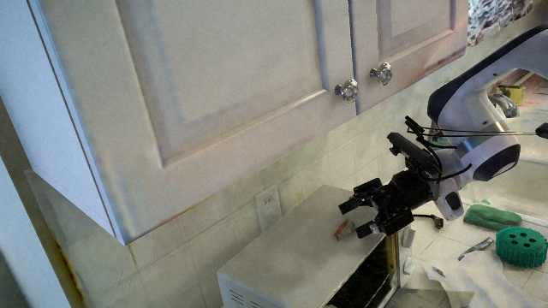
Comparing how far the spot at column 169, row 84 and the green cloth at pixel column 477, row 214 are from the camera, the farther is the green cloth at pixel column 477, row 214.
The depth gap between the small red green wedge at pixel column 339, row 235 and the farther metal spoon at pixel column 480, row 246 is 202 millimeters.
As the crow flies, the spot at column 312, row 186 to the thick green disc at pixel column 527, row 240 is 508 millimeters.
